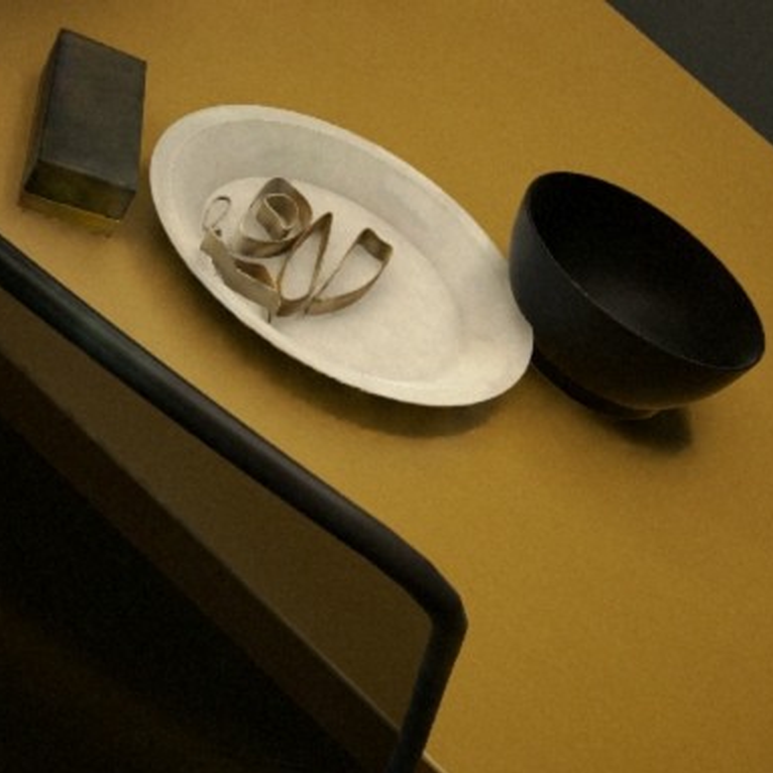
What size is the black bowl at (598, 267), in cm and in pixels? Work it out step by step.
True size ≈ 15.5 cm
Edge pixels: (519, 206), (710, 397)
Size in pixels = √((710 - 519)² + (397 - 206)²) = 270 px
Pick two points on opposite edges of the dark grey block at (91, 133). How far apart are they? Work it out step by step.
True size ≈ 5.8 cm
Edge pixels: (32, 123), (140, 142)
Size in pixels = √((140 - 32)² + (142 - 123)²) = 110 px
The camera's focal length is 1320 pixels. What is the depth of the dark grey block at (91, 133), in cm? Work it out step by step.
Depth = focal length · true size / size in pixels = 1320 · 5.8 / 110 = 69.6 cm
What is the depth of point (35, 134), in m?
0.655
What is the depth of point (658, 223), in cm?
85.4
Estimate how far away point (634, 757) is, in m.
0.606
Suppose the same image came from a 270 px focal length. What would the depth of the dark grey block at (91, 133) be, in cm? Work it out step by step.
Depth = focal length · true size / size in pixels = 270 · 5.8 / 110 = 14.2 cm
